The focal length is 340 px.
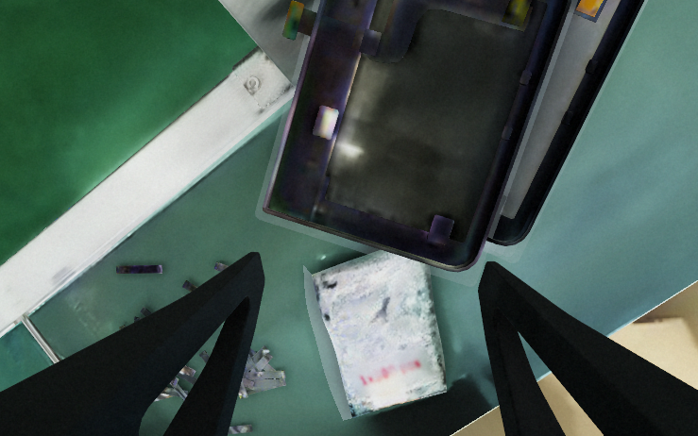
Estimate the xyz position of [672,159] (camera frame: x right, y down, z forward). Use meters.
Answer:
(0.259, -0.046, 0.263)

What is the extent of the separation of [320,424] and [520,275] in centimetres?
22.3

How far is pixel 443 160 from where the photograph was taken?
13.4 centimetres

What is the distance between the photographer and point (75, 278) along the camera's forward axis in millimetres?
316

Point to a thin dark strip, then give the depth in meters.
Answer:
[132, 269], 0.308 meters

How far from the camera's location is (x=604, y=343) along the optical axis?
0.214ft

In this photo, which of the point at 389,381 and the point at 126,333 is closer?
the point at 126,333

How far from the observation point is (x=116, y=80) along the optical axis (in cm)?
30.1

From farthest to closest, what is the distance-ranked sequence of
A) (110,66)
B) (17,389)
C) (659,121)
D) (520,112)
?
(110,66)
(659,121)
(520,112)
(17,389)

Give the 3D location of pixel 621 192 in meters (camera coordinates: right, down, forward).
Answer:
(0.222, -0.021, 0.268)

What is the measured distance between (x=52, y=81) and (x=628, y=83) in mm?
491

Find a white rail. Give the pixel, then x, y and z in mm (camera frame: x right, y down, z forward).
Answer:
(178,142), at (-149, -66, 296)

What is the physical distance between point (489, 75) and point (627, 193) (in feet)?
0.732

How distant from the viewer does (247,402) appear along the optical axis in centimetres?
31.1

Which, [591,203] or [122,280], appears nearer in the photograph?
[591,203]

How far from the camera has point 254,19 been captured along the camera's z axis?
6.87 inches

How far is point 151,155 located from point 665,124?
427mm

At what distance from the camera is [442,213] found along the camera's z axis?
136 millimetres

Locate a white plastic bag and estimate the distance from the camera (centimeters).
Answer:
(384,362), 28.3 centimeters

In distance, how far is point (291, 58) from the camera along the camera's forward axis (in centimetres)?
23.4
